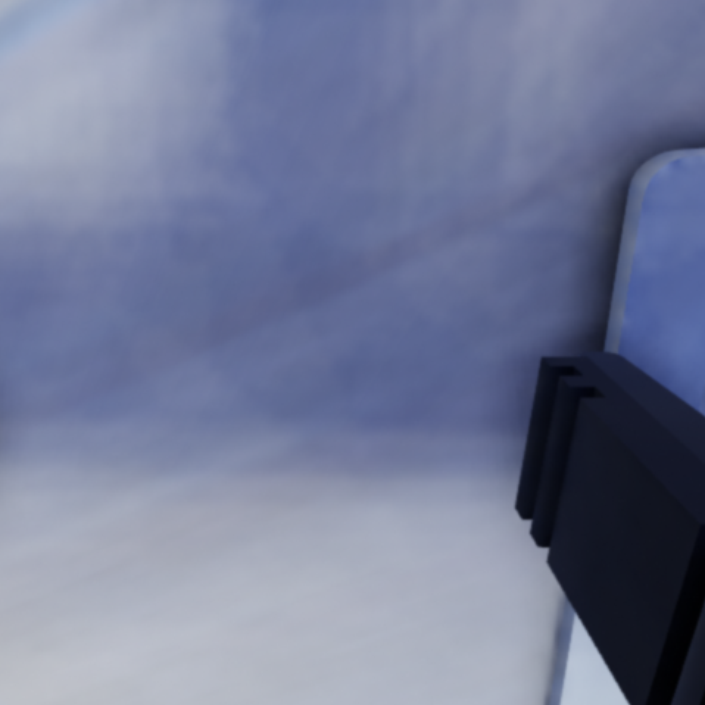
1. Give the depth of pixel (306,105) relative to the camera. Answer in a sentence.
It's about 0.073 m away.
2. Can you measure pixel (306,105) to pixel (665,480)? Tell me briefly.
0.048 m
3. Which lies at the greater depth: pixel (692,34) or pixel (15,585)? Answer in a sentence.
The farther one is pixel (15,585).
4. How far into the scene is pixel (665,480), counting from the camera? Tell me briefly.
About 0.049 m from the camera.
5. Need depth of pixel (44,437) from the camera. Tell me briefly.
Approximately 0.087 m.
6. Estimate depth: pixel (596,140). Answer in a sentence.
I'd estimate 0.078 m.
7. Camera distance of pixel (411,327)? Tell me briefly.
Close to 0.085 m.
